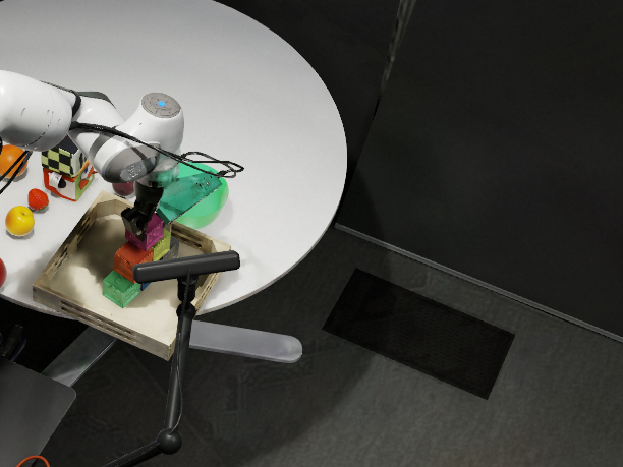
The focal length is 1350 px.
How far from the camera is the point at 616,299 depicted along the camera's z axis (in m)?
3.636

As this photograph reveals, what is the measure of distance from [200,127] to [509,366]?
1173mm

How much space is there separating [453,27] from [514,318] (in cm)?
95.9

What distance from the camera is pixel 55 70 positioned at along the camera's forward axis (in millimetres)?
3073

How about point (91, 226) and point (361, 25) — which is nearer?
point (91, 226)

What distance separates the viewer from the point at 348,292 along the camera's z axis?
373.1cm

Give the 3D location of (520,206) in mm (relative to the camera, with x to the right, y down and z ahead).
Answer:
(546, -72, 3517)

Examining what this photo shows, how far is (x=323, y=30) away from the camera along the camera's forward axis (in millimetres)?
3386

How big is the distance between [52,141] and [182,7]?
120.0 centimetres

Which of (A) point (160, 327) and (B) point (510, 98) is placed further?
(B) point (510, 98)

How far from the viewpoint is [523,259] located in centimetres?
366.0

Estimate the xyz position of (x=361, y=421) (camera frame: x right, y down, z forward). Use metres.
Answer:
(0.130, 0.486, 3.477)

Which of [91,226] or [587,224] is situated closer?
[91,226]

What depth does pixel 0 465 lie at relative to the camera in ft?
7.928

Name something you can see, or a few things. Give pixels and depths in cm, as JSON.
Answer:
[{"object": "printed cube", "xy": [80, 182], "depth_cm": 281.2}, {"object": "green block", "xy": [118, 288], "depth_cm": 265.2}, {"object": "yellow-orange fruit", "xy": [19, 226], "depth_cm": 272.3}]

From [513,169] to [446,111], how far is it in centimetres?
23.4

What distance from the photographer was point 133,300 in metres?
2.700

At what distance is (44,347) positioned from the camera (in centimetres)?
347.7
